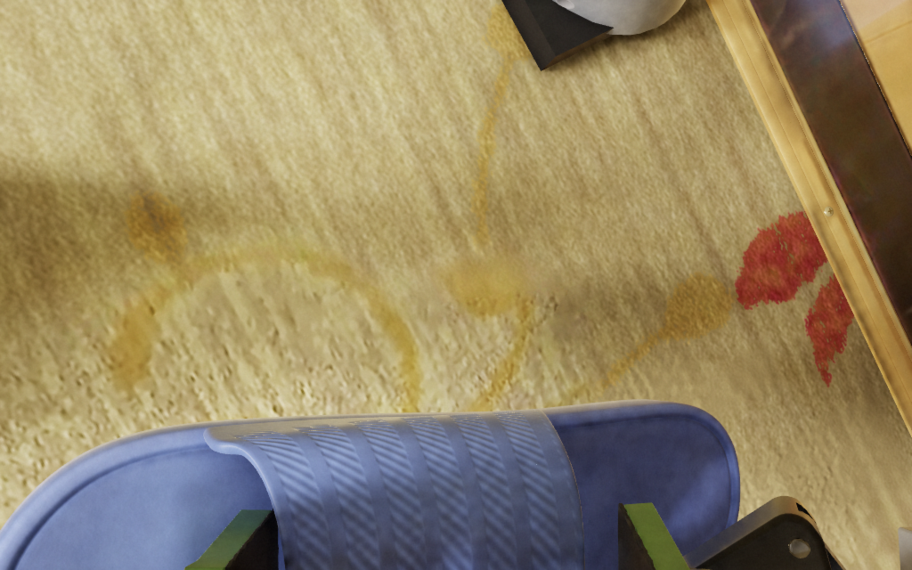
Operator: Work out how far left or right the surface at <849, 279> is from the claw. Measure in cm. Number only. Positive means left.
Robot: -28.8
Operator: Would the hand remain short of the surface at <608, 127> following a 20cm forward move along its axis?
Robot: Yes
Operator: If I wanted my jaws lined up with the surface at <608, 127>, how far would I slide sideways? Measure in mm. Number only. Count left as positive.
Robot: -105
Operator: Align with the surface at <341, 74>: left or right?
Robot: left
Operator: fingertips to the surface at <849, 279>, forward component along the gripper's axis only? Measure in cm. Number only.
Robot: 31.7
